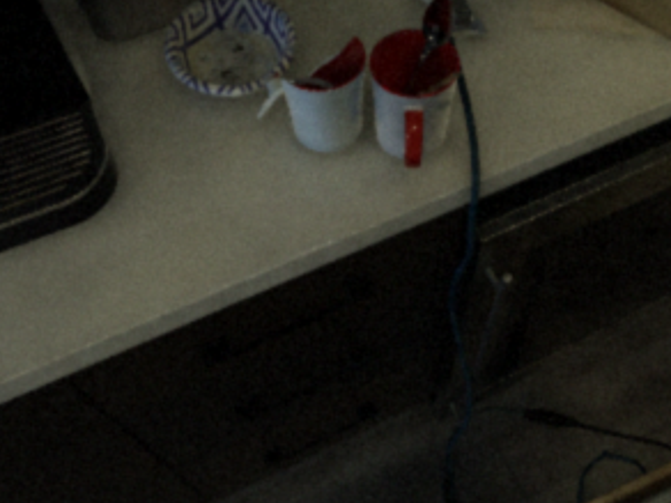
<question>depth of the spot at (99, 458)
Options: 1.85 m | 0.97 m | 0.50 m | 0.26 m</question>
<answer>0.97 m</answer>
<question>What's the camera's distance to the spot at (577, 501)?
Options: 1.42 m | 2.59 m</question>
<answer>1.42 m</answer>
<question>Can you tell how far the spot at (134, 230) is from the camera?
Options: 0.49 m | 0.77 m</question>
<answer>0.77 m</answer>
